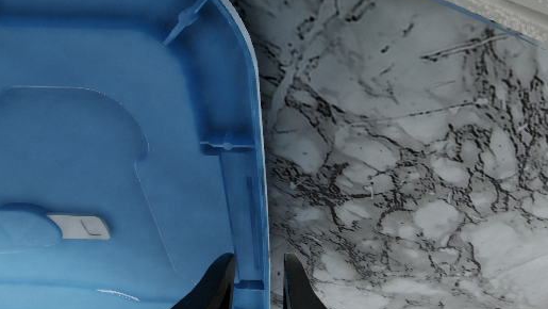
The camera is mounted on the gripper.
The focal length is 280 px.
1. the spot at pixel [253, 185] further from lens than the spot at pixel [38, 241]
nope
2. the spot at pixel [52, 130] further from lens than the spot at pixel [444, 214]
nope
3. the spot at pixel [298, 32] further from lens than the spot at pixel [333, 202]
nope
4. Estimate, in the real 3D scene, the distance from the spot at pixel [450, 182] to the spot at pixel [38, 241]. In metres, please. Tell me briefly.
About 0.215 meters, straight-line.
